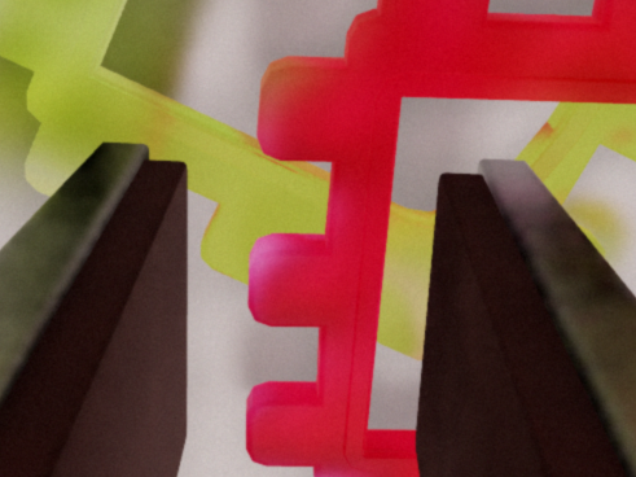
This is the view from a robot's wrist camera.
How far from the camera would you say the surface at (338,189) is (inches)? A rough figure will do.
Approximately 3 in.
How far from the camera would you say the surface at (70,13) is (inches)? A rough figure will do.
Approximately 3 in.
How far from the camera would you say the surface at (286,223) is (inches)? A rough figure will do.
Approximately 3 in.
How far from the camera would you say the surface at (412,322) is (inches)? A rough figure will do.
Approximately 3 in.
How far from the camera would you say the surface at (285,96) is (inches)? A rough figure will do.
Approximately 3 in.
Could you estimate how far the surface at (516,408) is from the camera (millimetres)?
Roughly 43 mm.
